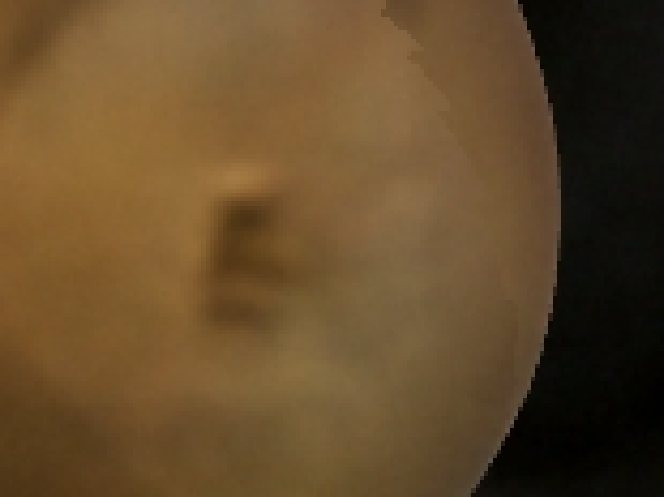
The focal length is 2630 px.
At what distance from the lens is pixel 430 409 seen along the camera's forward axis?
23.3 centimetres

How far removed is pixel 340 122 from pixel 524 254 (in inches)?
1.00

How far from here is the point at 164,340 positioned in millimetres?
219

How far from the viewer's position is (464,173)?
22.5 cm

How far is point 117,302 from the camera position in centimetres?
21.7

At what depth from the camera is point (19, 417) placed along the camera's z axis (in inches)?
8.76

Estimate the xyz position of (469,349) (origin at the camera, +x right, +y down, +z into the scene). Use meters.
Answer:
(0.012, 0.009, 0.231)

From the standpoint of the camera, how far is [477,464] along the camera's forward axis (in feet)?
0.809

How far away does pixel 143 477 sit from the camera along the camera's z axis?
8.91 inches

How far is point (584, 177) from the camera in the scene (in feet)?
0.998

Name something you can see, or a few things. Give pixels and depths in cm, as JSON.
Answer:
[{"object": "round brown toy", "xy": [177, 83], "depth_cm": 21.2}]

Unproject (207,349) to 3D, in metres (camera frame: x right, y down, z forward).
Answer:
(-0.010, 0.008, 0.220)

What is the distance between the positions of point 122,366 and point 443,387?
30 millimetres
